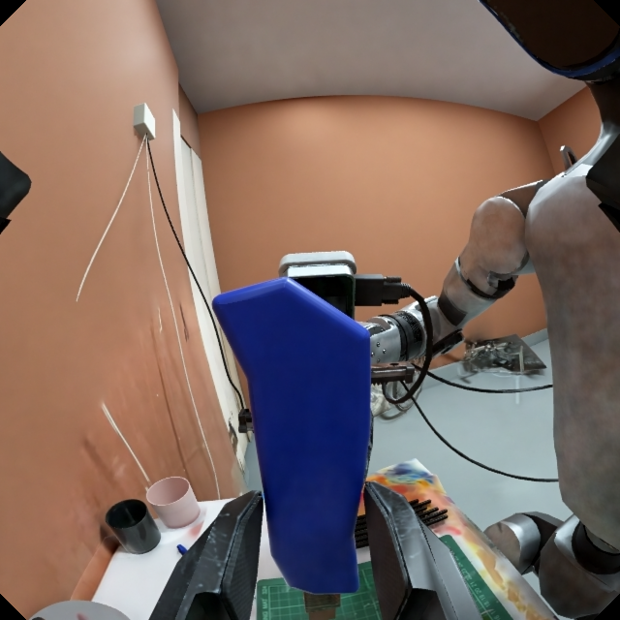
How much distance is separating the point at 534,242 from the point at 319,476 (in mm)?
190

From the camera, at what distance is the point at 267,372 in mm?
75

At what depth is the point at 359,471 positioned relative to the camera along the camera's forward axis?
0.077 m

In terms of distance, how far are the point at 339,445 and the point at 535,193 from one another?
222 mm

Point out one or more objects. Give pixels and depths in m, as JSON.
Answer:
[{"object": "black cup", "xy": [131, 532], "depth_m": 0.237}, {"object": "blue utility knife", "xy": [268, 337], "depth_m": 0.074}, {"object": "pale pink cup", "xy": [178, 502], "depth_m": 0.304}]

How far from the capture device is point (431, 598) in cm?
3.2

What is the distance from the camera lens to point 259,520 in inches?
2.90

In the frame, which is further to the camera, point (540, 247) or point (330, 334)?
point (540, 247)

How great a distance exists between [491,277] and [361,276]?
16.3 centimetres

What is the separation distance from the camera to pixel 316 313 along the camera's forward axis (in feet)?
0.244

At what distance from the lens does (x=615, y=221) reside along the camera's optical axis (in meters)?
0.009

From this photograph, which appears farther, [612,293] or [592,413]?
[592,413]

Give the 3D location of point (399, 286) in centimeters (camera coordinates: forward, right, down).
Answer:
(17.6, 5.6, -1.5)

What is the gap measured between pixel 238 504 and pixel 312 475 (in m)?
0.024

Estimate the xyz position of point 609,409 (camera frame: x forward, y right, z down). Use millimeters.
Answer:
(99, 181, 60)

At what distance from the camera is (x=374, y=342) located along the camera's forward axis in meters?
0.277

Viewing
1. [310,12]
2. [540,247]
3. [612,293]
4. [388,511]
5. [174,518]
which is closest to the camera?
[388,511]

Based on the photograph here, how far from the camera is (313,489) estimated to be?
0.076 m
